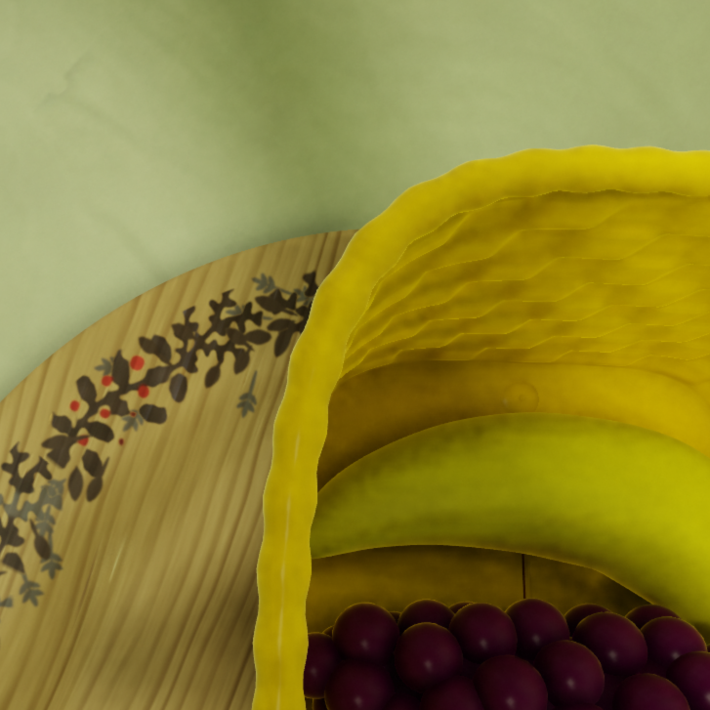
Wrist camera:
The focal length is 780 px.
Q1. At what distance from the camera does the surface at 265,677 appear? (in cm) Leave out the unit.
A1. 8.9

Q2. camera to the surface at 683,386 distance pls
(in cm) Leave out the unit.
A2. 22.9

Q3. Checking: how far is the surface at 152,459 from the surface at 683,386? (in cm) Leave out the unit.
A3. 15.0

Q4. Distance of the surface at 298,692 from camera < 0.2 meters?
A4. yes

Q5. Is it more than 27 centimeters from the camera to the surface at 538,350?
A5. no

